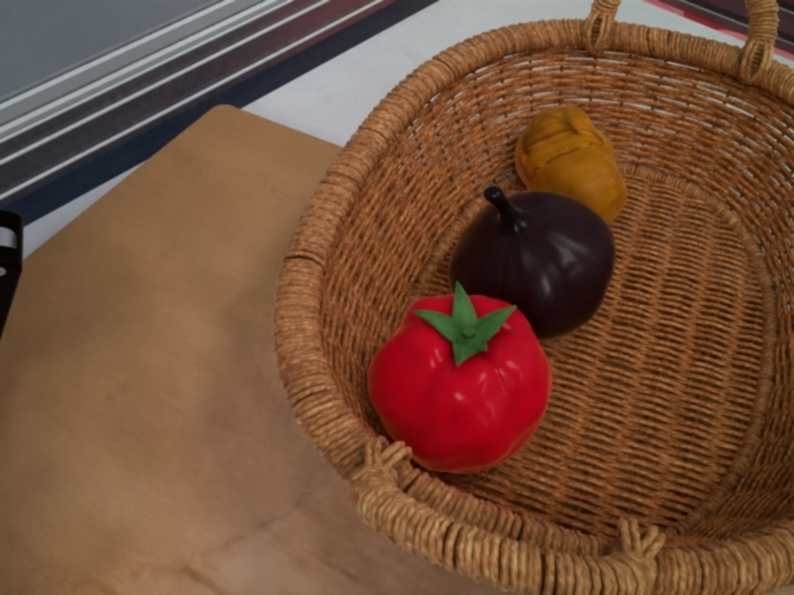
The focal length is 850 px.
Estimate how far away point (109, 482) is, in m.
0.405
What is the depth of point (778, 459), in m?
0.379
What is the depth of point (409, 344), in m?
0.364
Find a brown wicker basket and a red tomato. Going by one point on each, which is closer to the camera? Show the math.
Brown wicker basket: pixel (336, 413), depth ~ 31.9 cm
Red tomato: pixel (475, 375), depth ~ 35.2 cm
Compare the depths: 31.9 < 35.2
Closer: brown wicker basket
